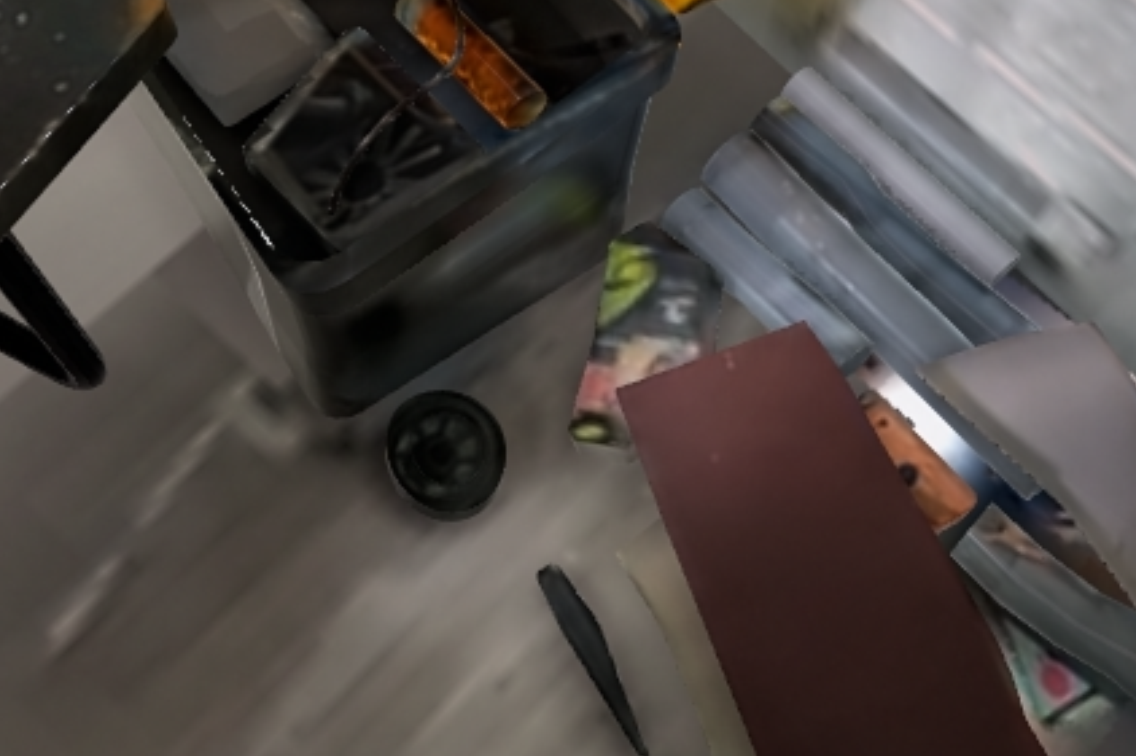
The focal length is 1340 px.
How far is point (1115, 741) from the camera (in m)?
0.541
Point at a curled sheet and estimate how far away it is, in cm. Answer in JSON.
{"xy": [1051, 375], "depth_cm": 57.1}
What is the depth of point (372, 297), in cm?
49.3
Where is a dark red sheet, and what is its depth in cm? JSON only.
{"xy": [747, 431], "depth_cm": 57.1}
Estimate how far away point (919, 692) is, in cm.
53.9
